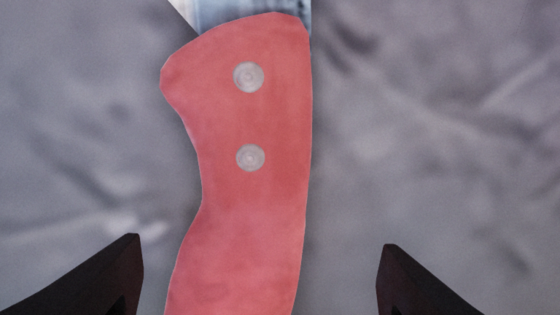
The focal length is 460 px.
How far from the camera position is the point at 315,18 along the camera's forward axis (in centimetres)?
12.6

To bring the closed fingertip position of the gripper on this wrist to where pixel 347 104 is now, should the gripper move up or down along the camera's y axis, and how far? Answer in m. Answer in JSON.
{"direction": "up", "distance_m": 0.040}

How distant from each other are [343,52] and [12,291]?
13.6 centimetres

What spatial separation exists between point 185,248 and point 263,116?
46mm

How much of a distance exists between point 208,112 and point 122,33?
0.038 meters

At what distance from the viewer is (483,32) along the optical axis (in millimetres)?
128

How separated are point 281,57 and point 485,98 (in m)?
0.064

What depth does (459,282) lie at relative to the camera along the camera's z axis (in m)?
0.157

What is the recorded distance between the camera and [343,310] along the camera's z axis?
16.1 centimetres

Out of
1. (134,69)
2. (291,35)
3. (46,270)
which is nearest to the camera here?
(291,35)

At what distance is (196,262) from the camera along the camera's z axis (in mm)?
131

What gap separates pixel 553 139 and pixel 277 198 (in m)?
0.085

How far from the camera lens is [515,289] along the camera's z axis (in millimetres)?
158

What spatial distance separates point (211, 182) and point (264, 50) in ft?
0.121

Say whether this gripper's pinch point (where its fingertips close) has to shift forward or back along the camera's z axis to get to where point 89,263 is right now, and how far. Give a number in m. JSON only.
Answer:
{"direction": "back", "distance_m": 0.025}

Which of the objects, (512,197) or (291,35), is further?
(512,197)

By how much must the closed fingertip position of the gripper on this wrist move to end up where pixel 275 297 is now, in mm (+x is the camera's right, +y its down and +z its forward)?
(3, 16, 20)

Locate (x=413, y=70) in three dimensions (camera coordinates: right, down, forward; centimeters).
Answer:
(3.8, -2.5, 13.2)

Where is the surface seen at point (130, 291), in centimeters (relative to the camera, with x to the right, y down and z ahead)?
(-3.4, 3.1, 10.6)

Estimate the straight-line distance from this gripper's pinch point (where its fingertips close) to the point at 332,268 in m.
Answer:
0.047

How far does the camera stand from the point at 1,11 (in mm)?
125

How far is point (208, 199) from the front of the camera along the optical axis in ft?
0.409

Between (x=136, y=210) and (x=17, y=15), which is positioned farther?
(x=136, y=210)

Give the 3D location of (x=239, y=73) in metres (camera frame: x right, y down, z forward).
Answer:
(-0.010, -0.020, 0.110)

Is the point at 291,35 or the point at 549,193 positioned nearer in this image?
the point at 291,35

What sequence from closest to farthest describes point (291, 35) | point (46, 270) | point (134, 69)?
point (291, 35)
point (134, 69)
point (46, 270)

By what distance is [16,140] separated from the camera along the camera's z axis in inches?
5.47
